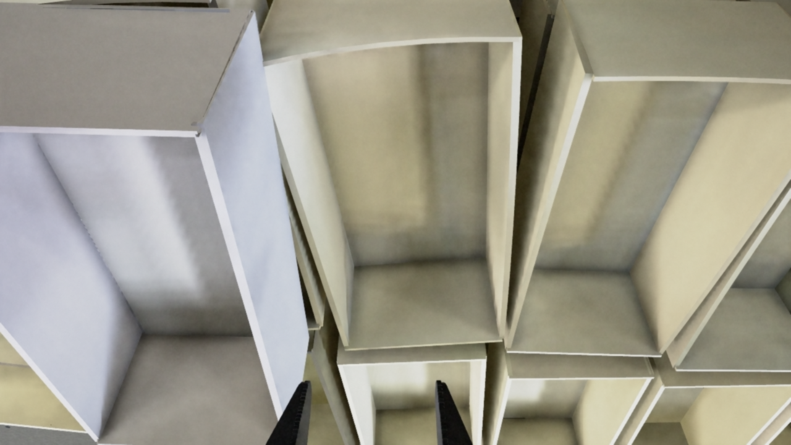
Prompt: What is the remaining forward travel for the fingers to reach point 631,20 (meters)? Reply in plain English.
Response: The approach depth from the fingertips to point 631,20 is about 0.103 meters.

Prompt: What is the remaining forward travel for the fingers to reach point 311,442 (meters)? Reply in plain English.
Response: The approach depth from the fingertips to point 311,442 is about 0.150 meters.

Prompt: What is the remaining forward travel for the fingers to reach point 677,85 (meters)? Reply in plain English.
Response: The approach depth from the fingertips to point 677,85 is about 0.126 meters.

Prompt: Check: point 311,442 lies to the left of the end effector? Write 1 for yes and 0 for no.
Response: 1

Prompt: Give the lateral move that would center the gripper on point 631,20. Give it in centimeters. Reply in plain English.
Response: The left/right gap between the gripper fingers and point 631,20 measures 8.4 centimeters right.

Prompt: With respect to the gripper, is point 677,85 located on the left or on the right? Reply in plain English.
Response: To bring the tool in line with point 677,85, nudge it right.

